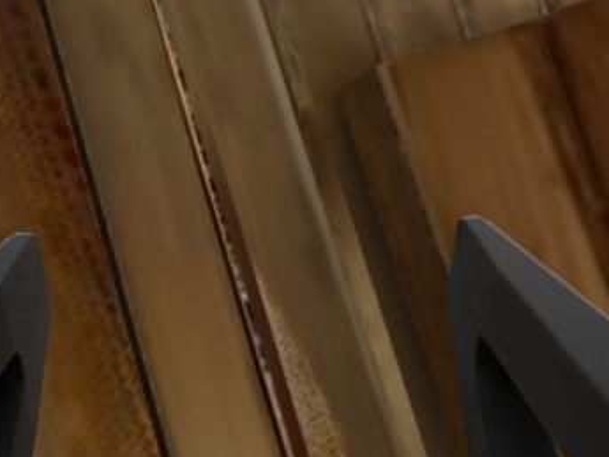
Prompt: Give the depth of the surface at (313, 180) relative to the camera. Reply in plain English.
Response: Roughly 9.3 inches from the viewpoint.

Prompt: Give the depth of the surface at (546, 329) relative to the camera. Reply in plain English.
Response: Roughly 3.3 inches from the viewpoint.

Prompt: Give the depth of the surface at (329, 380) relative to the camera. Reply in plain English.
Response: Roughly 9.1 inches from the viewpoint.

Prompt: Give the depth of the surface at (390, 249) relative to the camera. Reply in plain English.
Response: Roughly 9.5 inches from the viewpoint.

